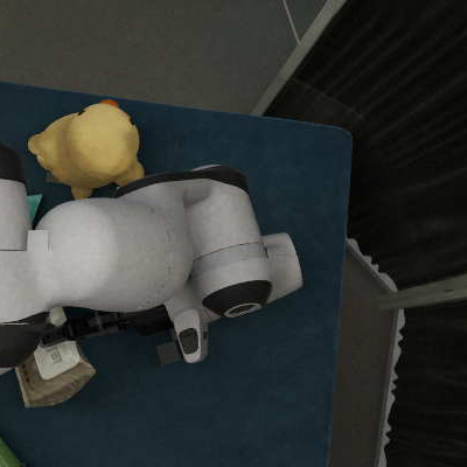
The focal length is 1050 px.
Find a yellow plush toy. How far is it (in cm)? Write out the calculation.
Position in the image: (105, 157)
Endpoints: (72, 114), (102, 185)
Apparent size = √((102 − 72)² + (185 − 114)²) = 77 px
Real size ≈ 10.4 cm
Depth = focal length × real size ÷ apparent size = 1050 × 10.4 ÷ 77 = 141.8 cm
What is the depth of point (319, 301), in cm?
155.8
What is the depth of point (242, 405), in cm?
151.4
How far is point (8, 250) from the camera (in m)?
0.918
